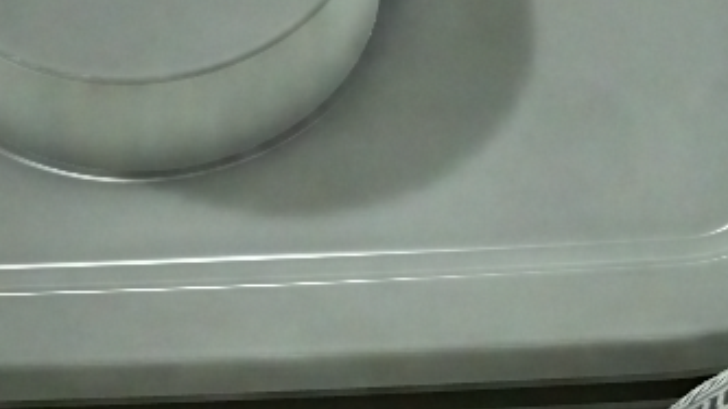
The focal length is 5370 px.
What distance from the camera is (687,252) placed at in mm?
558

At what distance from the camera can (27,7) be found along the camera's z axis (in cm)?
56.5

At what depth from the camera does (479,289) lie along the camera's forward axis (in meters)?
0.554

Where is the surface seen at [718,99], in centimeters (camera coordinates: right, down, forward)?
(3.8, -1.1, 57.2)

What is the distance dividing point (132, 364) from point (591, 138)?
5.6 centimetres

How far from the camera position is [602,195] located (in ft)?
1.852

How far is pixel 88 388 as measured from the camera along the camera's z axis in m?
0.553

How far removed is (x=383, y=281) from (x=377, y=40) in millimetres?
35

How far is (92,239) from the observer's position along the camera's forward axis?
56.3cm

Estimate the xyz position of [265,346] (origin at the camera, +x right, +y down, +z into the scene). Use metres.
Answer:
(-0.010, 0.015, 0.551)

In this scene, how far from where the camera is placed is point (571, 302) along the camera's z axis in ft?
1.813

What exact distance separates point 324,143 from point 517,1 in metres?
0.028

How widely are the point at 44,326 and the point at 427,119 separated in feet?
0.160

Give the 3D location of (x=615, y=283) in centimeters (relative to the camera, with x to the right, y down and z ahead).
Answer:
(2.6, 0.8, 55.4)

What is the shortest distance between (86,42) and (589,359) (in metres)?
0.063

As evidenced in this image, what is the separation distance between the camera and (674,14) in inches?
22.80

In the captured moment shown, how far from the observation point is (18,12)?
0.565 meters
